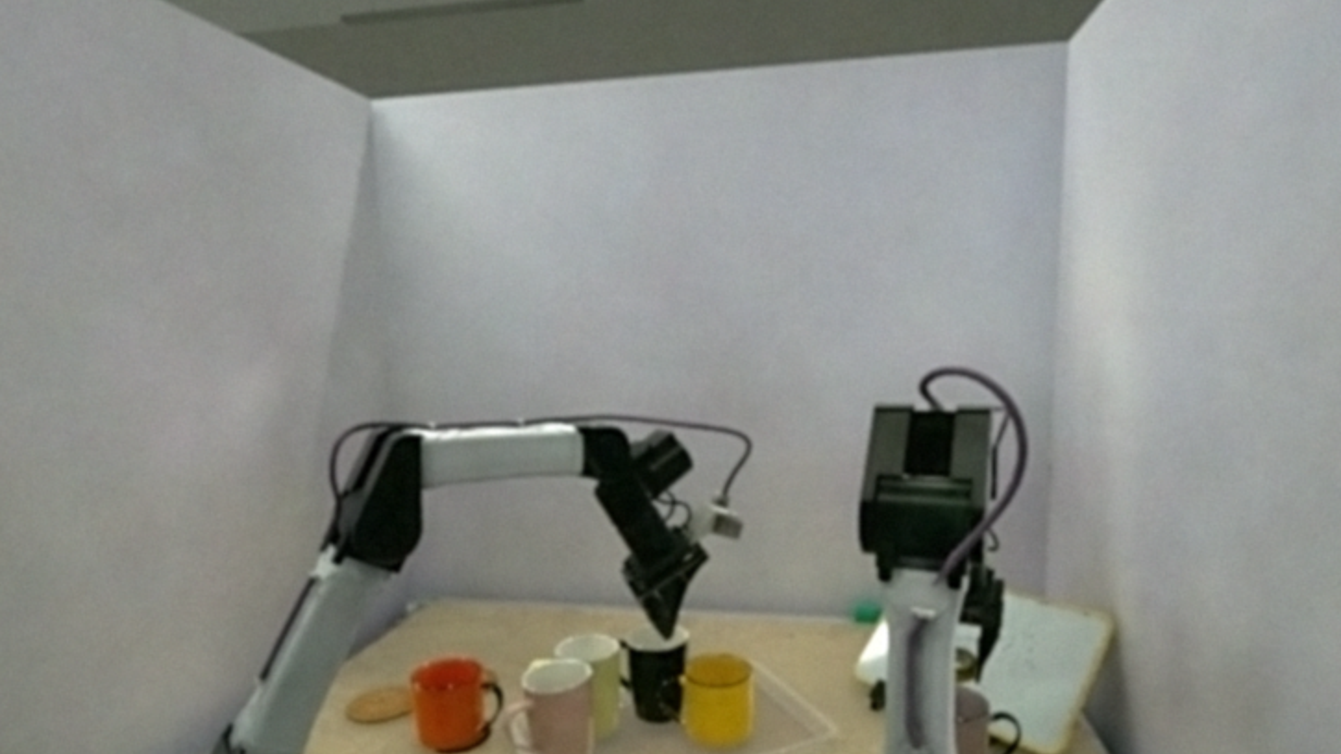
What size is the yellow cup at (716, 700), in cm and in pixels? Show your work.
Real span ≈ 12.2 cm
Opposite edges: (658, 700), (752, 700)
Span in pixels = 752 - 658 = 94 px
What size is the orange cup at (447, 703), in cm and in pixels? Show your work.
Real span ≈ 11.5 cm
Opposite edges: (412, 708), (504, 697)
Span in pixels = √((504 - 412)² + (708 - 697)²) = 93 px
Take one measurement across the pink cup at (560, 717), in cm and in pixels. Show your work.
Real span ≈ 11.0 cm
Opposite edges: (501, 717), (593, 717)
Span in pixels = 593 - 501 = 92 px
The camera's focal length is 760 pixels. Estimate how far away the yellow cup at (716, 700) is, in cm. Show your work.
Distance from the camera = focal length · real span / span in pixels = 760 · 12.2 / 94 = 98.6 cm
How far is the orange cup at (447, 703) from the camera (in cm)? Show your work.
Distance from the camera = focal length · real span / span in pixels = 760 · 11.5 / 93 = 94.0 cm
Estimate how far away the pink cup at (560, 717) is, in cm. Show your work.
Distance from the camera = focal length · real span / span in pixels = 760 · 11.0 / 92 = 90.9 cm
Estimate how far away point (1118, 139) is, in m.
0.982
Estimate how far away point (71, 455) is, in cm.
86.0
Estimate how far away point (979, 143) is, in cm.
123.2
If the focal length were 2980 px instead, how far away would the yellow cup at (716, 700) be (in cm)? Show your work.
Distance from the camera = focal length · real span / span in pixels = 2980 · 12.2 / 94 = 386.8 cm
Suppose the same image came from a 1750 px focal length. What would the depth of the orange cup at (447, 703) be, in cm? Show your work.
Distance from the camera = focal length · real span / span in pixels = 1750 · 11.5 / 93 = 216.4 cm
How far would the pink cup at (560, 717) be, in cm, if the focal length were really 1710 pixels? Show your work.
Distance from the camera = focal length · real span / span in pixels = 1710 · 11.0 / 92 = 204.5 cm
